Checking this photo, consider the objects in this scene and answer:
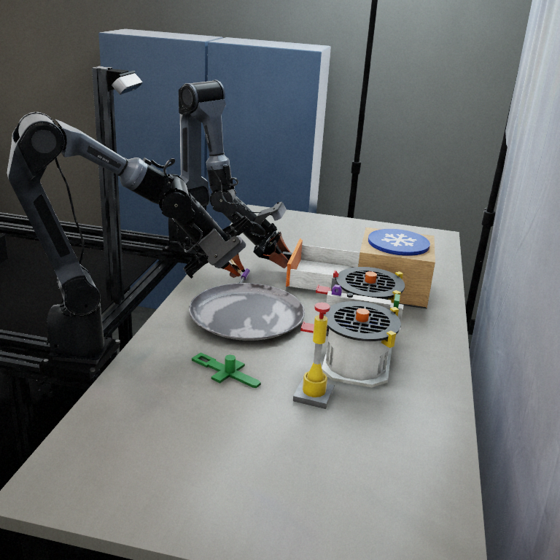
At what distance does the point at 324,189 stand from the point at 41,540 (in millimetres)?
2120

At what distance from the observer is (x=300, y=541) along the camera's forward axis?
0.875 m

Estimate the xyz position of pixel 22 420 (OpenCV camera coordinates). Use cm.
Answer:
(-55.8, 30.4, 138.3)

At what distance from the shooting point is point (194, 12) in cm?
263.6

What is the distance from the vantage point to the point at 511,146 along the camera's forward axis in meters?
1.644

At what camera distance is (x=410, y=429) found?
110.9cm

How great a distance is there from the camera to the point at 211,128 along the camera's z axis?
5.012 feet

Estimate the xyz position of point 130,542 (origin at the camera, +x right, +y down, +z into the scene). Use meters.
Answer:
(-0.200, 0.352, 0.858)

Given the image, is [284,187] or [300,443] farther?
[284,187]

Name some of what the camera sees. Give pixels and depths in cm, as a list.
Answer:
- holder (307,392): 115.7 cm
- grille (361,319): 121.6 cm

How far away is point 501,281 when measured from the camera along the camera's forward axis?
1.511m

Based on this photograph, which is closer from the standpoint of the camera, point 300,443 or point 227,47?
point 300,443

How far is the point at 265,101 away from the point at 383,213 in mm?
729

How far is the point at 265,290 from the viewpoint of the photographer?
153.8cm

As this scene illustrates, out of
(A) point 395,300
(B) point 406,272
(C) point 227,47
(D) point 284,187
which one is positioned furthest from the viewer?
(D) point 284,187

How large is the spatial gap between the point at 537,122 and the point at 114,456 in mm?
1075

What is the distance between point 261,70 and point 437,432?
1.734 m

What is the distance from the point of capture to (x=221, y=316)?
56.24 inches
